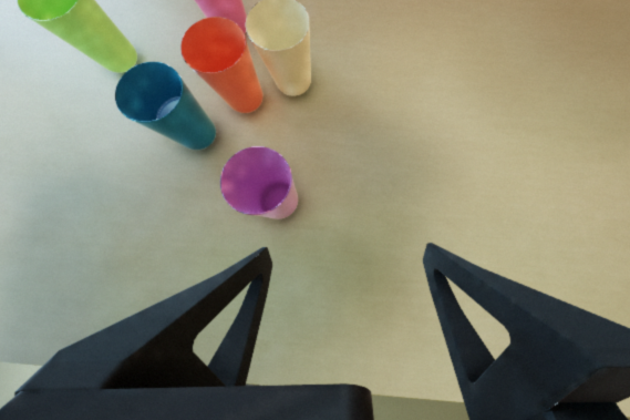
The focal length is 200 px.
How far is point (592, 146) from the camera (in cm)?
31.8
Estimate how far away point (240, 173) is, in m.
0.246
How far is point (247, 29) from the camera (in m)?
0.246
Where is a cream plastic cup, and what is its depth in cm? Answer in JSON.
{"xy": [282, 24], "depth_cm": 27.8}
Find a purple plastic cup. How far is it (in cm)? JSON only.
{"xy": [266, 180], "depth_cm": 28.7}
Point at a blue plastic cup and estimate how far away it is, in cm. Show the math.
Pixel: (172, 116)
Edge pixels: (155, 131), (182, 78)
Size in pixels = sqrt((182 - 155)^2 + (131 - 78)^2) = 59 px
True size: about 7.0 cm
Distance = focal length * true size / size in pixels = 200 * 7.0 / 59 = 23.7 cm
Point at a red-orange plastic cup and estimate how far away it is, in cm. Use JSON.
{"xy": [228, 65], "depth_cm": 29.8}
